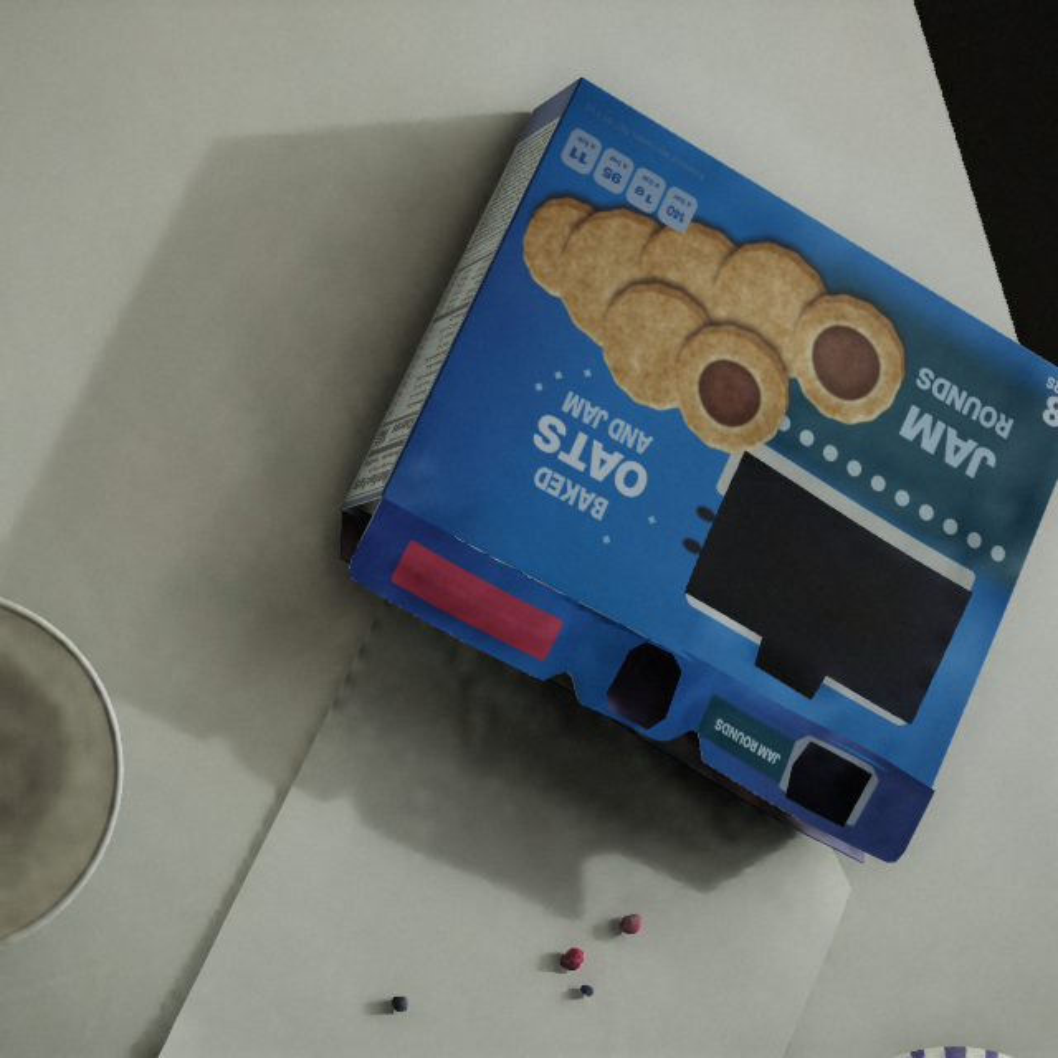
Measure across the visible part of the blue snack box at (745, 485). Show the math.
Physical size ≈ 20.2 cm
Edges: (435, 310), (998, 628)
Apparent size = √((998 - 435)² + (628 - 310)²) = 647 px
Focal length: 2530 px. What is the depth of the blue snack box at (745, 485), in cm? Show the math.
Distance from the camera = focal length × physical size / apparent size = 2530 × 20.2 / 647 = 79.0 cm
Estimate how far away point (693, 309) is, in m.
0.76
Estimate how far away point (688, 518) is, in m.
0.76
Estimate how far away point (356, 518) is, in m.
0.76
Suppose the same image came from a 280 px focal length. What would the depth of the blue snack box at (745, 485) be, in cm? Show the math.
Distance from the camera = focal length × physical size / apparent size = 280 × 20.2 / 647 = 8.7 cm
